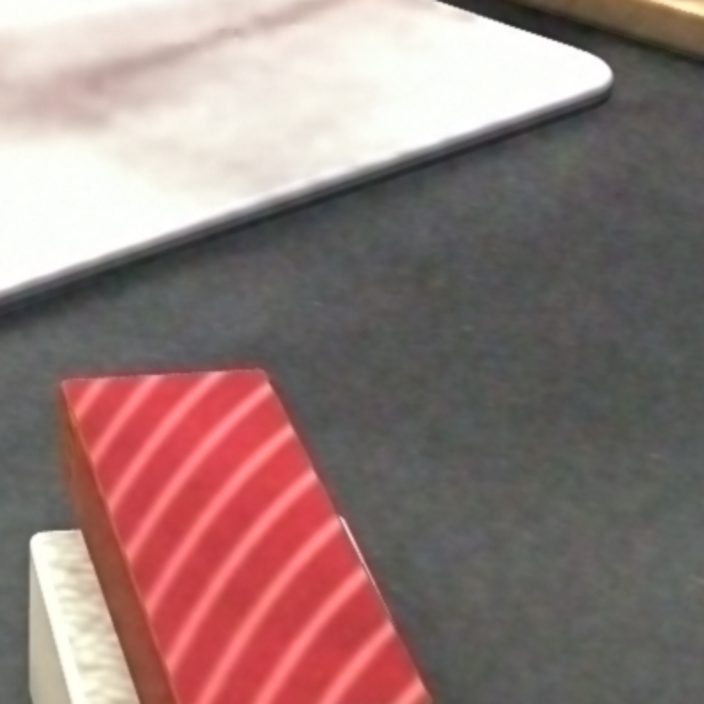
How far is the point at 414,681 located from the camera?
0.891 ft

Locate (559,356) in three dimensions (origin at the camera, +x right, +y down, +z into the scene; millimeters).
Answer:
(31, 1, 422)

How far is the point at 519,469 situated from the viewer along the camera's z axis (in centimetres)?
38.8

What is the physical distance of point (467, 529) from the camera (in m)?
0.372

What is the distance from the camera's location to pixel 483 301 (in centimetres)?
43.9

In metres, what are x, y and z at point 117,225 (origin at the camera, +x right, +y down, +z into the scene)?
(-0.036, -0.019, 0.443)

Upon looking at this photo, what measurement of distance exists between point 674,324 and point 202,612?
0.554ft

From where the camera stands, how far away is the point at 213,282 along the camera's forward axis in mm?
441

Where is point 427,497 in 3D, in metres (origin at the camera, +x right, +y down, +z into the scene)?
(0.010, 0.019, 0.379)

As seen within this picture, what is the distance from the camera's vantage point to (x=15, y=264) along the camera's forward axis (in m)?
0.427

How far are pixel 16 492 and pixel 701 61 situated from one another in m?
0.218

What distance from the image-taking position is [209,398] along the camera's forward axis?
32.5 cm

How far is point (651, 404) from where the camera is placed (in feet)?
1.342

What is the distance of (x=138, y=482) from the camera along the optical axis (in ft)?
1.003
